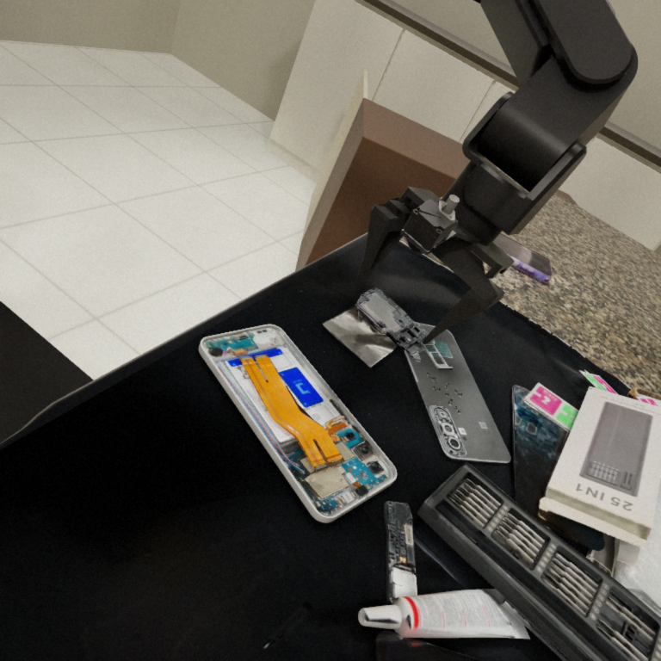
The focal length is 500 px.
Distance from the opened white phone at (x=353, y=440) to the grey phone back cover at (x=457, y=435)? About 10.3 centimetres
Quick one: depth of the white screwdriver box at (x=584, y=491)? About 37.4 centimetres
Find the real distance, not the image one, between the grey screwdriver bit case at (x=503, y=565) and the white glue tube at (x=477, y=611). About 4.0 centimetres
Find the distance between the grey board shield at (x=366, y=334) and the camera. About 45.8 centimetres
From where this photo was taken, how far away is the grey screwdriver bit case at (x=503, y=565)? About 31.6 centimetres
